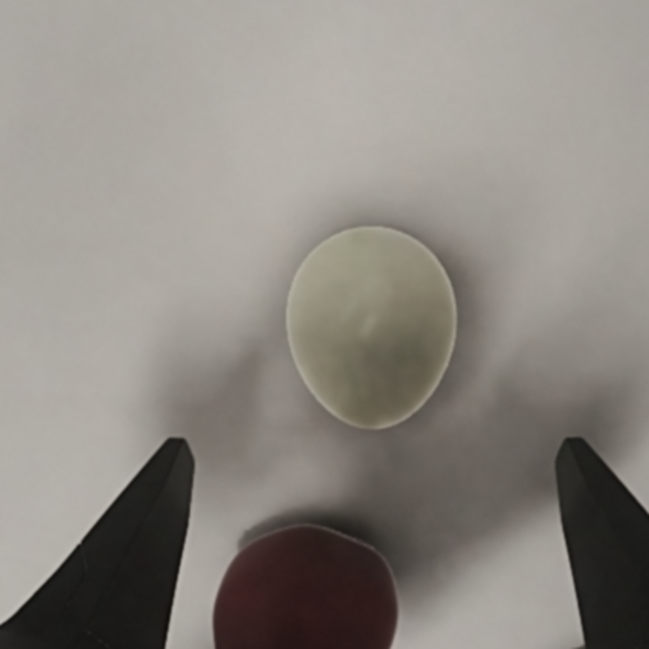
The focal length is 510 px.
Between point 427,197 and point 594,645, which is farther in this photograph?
point 427,197

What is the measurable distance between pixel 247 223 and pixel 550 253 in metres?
0.100

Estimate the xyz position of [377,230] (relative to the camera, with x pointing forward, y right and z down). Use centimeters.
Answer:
(13.2, 1.4, -2.5)

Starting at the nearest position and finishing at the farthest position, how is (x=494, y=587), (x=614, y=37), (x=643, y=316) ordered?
(x=614, y=37) → (x=643, y=316) → (x=494, y=587)

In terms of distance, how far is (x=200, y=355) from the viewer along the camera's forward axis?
0.181 metres

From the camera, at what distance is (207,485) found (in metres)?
0.203

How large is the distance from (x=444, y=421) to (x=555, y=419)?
0.044 m

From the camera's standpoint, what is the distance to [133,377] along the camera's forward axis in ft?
0.613

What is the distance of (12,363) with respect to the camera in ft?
0.625

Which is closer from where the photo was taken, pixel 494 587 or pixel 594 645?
pixel 594 645

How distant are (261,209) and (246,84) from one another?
0.040 m

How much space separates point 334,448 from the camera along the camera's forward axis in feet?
0.625

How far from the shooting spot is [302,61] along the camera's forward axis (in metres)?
0.142

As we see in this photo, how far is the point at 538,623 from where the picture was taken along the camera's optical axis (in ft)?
0.738

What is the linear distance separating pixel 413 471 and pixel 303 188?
11.4cm

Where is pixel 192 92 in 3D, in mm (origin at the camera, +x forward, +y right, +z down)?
(148, -43, -74)

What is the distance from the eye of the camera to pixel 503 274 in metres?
0.161
